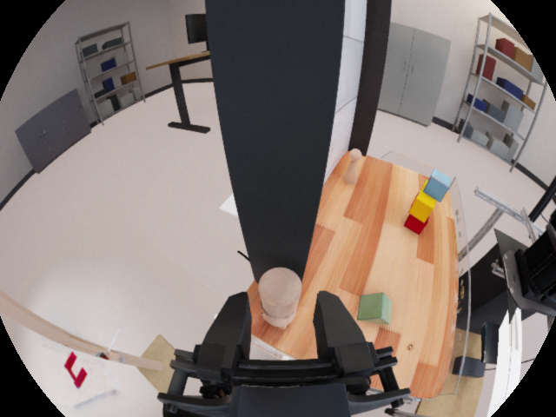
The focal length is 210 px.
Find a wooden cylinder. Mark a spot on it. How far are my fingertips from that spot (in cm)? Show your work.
Where the fingertips would meet: pixel (282, 305), depth ≈ 10.8 cm
Wooden cylinder: pixel (283, 290), depth ≈ 12.6 cm
Ahead = object depth − fingertip depth = 12.6 − 10.8 = 1.8 cm
Right of the fingertips ≈ 0.1 cm
Down from the fingertips ≈ -0.2 cm
Distance = √(ahead² + right² + down²) = √(1.8² + 0.1² + (-0.2)²) = 1.8 cm
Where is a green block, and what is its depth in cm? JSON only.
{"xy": [374, 307], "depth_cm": 17.7}
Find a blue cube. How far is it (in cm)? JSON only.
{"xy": [438, 178], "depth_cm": 20.8}
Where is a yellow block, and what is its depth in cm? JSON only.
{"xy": [424, 208], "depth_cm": 22.0}
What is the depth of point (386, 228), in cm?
26.6
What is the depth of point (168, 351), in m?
0.536
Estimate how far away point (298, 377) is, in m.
0.062
